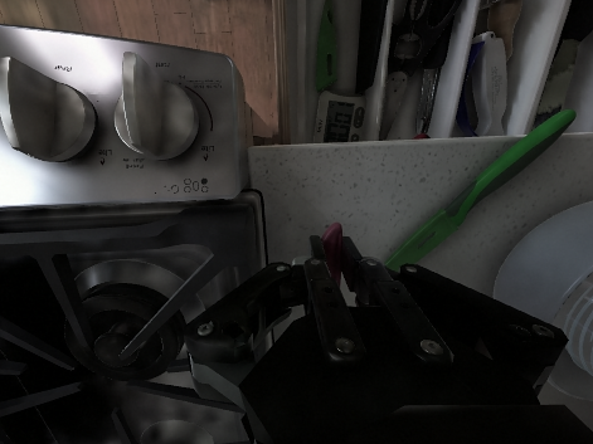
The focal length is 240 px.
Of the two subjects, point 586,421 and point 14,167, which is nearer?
point 14,167

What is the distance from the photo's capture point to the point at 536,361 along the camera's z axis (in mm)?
79

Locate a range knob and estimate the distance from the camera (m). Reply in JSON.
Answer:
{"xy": [30, 112], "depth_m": 0.133}

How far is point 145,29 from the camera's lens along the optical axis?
86.7 centimetres

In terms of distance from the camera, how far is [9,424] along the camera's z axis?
0.296m

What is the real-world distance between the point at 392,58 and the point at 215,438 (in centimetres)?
58.0

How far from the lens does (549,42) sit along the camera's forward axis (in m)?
0.275

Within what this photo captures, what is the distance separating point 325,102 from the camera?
306 millimetres

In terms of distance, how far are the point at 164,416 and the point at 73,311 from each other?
0.257 m

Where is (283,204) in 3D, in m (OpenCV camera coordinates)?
(-0.012, -0.015, 0.203)

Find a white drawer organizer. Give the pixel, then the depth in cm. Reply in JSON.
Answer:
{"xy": [349, 35], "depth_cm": 29.5}

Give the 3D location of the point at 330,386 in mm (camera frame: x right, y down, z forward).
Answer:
(9, 43, 62)

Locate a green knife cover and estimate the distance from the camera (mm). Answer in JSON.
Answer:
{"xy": [329, 45], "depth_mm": 292}

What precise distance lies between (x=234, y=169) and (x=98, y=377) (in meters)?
0.345

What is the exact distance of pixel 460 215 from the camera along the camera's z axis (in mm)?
207

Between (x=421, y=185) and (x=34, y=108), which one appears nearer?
(x=34, y=108)

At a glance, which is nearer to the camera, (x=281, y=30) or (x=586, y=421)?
(x=281, y=30)

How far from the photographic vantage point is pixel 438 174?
0.668ft

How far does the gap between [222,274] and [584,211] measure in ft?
1.035

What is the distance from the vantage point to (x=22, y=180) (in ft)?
0.503
